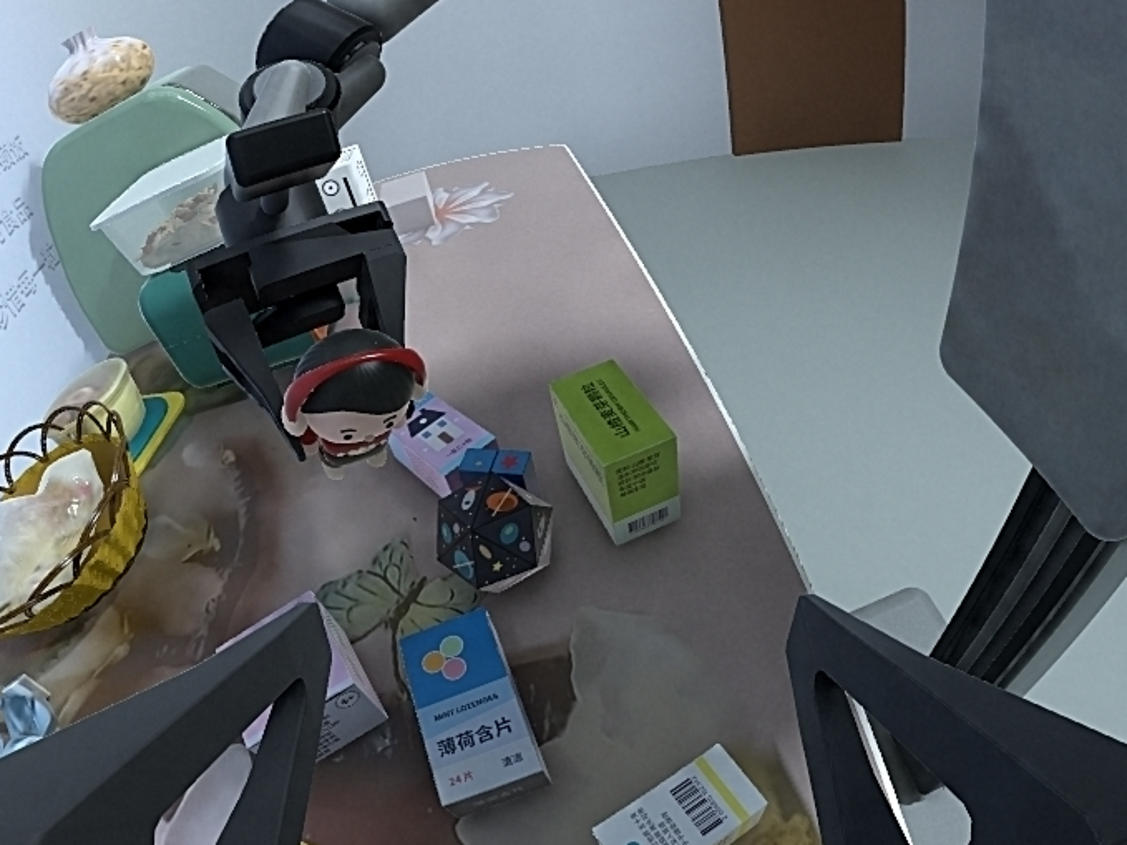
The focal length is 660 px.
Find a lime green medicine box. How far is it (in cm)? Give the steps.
Pixel: (641, 492)
Endpoints: (586, 368), (656, 527)
Size in the image = √((656 - 586)² + (527 - 368)²) = 174 px
Real size ≈ 10.3 cm
Depth = focal length · real size / size in the image = 660 · 10.3 / 174 = 39.1 cm
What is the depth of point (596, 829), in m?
0.251
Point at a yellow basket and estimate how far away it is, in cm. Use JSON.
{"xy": [97, 580], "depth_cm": 42.1}
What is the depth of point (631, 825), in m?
0.249
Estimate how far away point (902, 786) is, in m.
0.729
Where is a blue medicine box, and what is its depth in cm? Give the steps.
Pixel: (455, 711)
Endpoints: (421, 731), (519, 695)
Size in the image = √((519 - 421)² + (731 - 695)²) = 104 px
Real size ≈ 5.1 cm
Depth = focal length · real size / size in the image = 660 · 5.1 / 104 = 32.4 cm
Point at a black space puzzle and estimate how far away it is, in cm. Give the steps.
Pixel: (475, 538)
Endpoints: (438, 517), (552, 523)
Size in the image = √((552 - 438)² + (523 - 517)²) = 114 px
Real size ≈ 6.4 cm
Depth = focal length · real size / size in the image = 660 · 6.4 / 114 = 37.1 cm
